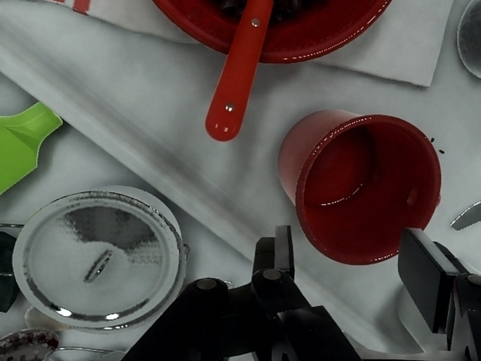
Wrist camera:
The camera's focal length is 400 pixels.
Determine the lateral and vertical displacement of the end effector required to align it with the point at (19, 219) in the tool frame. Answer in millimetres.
left: 207 mm, then down: 33 mm

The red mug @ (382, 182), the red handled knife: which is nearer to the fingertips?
the red mug

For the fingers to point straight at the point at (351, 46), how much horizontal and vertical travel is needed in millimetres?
right: 26 mm, then up: 85 mm

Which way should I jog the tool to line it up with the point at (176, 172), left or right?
left

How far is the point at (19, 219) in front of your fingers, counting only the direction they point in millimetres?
107 mm

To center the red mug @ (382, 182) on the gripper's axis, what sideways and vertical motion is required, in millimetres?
right: 52 mm, then down: 13 mm

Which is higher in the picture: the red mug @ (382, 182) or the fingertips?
the red mug @ (382, 182)

